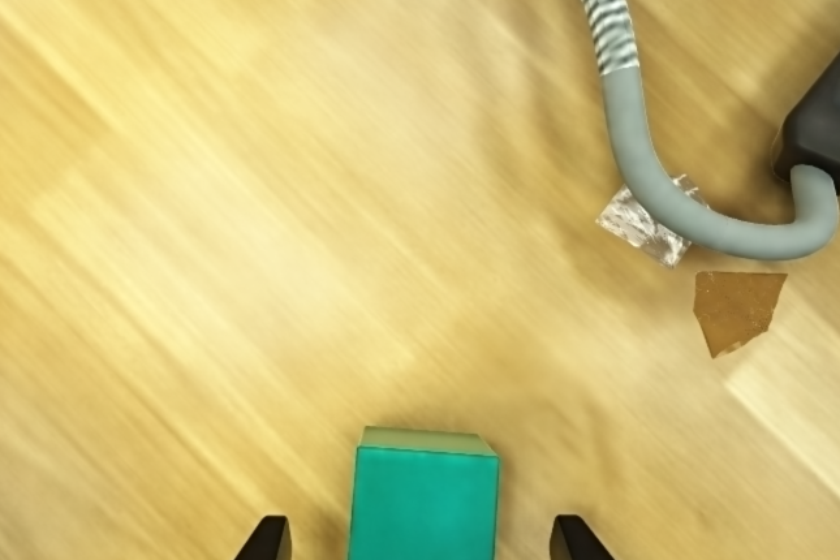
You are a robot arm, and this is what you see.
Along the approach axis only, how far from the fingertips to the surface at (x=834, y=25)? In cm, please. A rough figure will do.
Still 8 cm.
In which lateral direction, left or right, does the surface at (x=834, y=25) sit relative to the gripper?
Looks like right.
